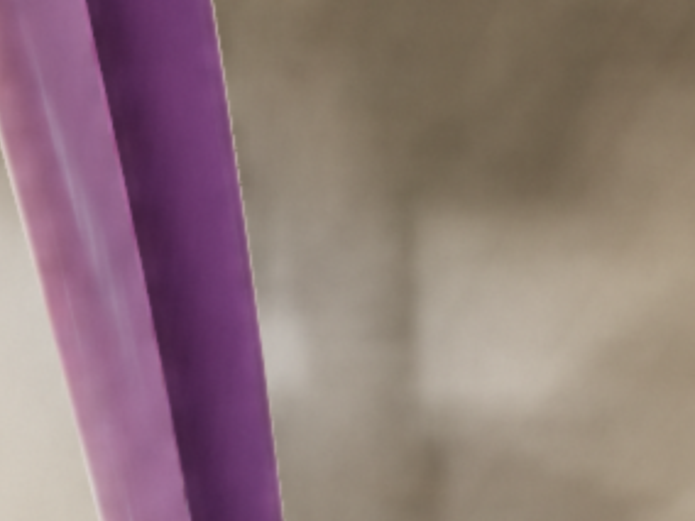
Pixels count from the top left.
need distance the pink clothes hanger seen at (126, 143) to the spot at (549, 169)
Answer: 4.4 cm
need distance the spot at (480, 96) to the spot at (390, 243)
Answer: 1.3 cm
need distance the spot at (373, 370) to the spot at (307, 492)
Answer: 1.4 cm
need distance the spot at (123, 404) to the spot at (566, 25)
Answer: 4.5 cm
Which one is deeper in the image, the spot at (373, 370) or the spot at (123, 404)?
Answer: the spot at (373, 370)
